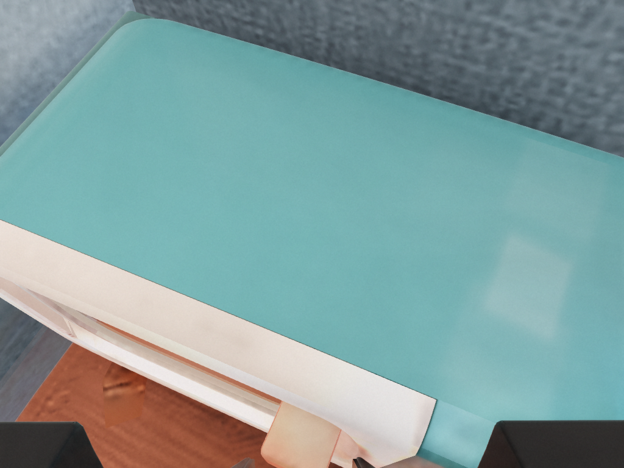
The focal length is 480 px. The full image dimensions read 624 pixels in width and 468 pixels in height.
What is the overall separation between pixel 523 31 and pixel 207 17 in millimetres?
123

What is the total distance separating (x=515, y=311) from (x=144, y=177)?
0.10m

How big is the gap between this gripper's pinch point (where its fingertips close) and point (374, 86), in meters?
0.12

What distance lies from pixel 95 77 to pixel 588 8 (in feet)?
0.48

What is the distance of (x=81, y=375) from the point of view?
0.26 metres

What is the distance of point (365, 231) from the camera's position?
4.82 inches

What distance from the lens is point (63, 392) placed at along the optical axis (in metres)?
0.25

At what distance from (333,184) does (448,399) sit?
0.06m

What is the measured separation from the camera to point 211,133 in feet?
0.45

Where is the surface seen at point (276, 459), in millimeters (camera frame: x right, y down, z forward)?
(-9, 57, 120)

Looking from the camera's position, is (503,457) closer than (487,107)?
Yes

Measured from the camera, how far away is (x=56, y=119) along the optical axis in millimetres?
141

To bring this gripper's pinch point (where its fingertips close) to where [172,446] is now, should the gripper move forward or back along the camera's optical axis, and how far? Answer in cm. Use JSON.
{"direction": "forward", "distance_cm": 9.4}

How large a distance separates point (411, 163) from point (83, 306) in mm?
93

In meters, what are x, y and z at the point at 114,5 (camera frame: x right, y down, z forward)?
(-0.134, -0.154, 0.322)

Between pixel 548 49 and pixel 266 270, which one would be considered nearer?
pixel 266 270

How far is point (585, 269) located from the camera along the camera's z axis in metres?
0.12

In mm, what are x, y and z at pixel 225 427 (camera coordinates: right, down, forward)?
(-44, 99, 244)

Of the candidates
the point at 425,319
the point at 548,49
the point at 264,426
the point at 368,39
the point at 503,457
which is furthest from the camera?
the point at 264,426

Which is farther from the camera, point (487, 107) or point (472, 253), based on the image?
point (487, 107)

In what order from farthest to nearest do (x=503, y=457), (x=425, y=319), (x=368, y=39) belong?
1. (x=368, y=39)
2. (x=425, y=319)
3. (x=503, y=457)

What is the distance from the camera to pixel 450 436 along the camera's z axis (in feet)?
0.33

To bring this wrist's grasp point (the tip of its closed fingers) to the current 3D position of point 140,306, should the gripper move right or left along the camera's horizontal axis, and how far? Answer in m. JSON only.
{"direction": "left", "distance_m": 0.038}

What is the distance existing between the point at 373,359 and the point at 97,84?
0.12 m

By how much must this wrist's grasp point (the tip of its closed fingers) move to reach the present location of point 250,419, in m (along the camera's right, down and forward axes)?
(-0.026, 0.013, 0.072)

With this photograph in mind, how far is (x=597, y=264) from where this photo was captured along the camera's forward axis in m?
0.12

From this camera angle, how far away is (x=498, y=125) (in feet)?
0.46
